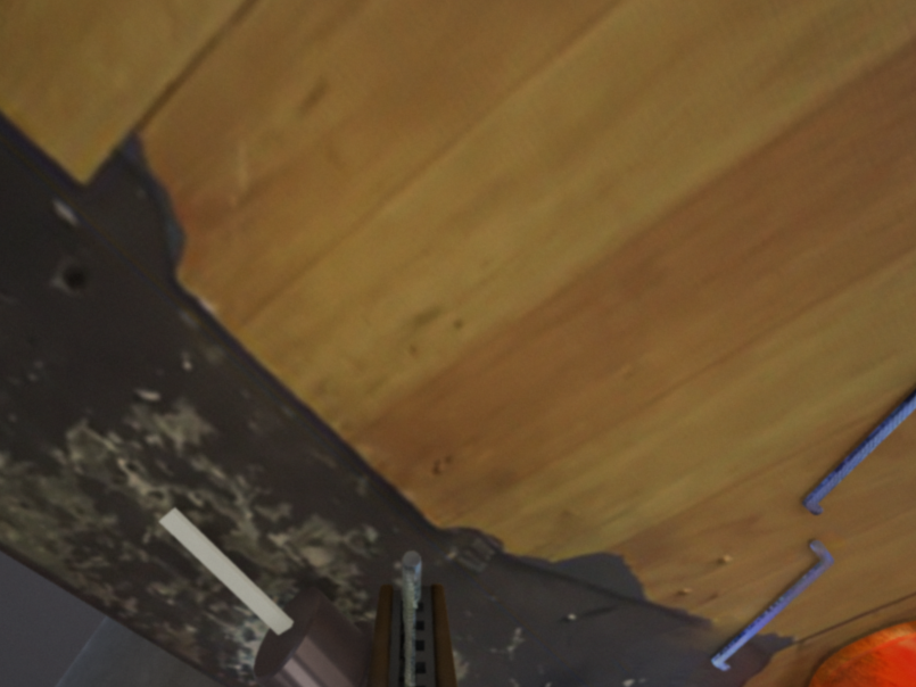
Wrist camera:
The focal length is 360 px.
(1) Say the depth of the tension wrench at 814,572.
Solution: about 0.139 m
(2) Tell me the sideways distance I'd have to cover to line up with the tension wrench at 814,572.
Solution: right: 0.157 m
